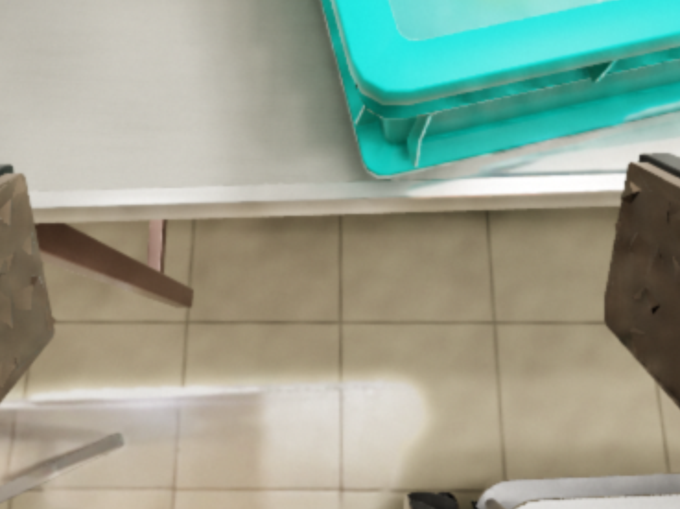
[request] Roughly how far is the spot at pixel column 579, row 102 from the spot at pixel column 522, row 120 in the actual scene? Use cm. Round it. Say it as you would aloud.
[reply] Three centimetres
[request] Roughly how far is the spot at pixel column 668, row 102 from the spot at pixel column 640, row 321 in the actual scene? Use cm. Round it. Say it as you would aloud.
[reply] Thirty centimetres
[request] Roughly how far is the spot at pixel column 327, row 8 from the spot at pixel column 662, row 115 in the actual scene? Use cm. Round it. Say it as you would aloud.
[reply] Twenty centimetres
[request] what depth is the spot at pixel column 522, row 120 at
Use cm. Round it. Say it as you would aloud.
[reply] Thirty-two centimetres
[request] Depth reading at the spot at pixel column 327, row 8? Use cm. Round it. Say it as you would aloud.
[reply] Thirty-three centimetres
